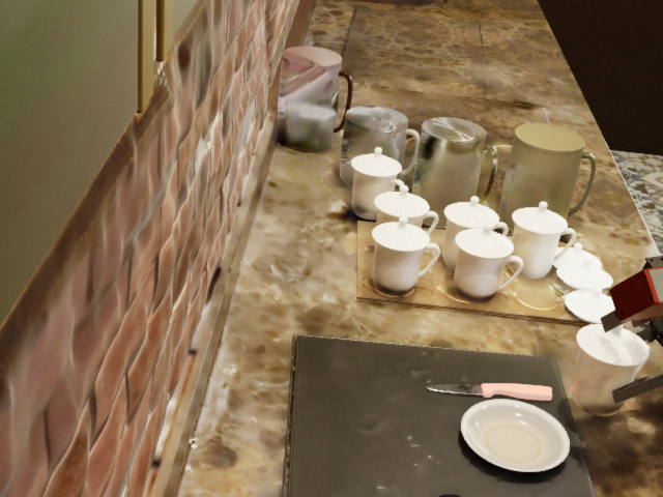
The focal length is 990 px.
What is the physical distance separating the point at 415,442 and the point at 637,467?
30.4cm

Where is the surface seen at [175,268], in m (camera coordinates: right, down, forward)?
(-0.185, 0.024, 1.172)

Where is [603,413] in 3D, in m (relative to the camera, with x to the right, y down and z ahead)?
(0.372, 0.226, 1.351)

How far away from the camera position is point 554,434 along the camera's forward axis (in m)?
1.353

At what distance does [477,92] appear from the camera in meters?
2.590

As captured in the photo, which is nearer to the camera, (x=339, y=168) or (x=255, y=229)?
(x=255, y=229)

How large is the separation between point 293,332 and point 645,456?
0.546 metres

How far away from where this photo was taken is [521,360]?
1523 mm

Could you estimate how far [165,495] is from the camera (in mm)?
1149

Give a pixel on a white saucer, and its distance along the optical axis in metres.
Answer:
(508, 432), 1.361 metres

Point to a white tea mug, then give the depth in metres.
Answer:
(395, 264), 1.614 metres

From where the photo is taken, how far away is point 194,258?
1315 millimetres

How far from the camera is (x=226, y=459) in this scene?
4.184 feet

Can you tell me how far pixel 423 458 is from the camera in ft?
4.280

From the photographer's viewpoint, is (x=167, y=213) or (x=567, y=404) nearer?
(x=167, y=213)

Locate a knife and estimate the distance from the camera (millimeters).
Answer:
(513, 391), 1435 millimeters

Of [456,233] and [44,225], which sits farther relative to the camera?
[456,233]

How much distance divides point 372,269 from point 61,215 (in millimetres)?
1085

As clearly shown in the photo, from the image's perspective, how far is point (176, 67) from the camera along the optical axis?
1.051 m

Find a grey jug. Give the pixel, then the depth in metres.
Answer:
[299, 64], 2.037 metres

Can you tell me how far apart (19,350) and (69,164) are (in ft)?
0.454
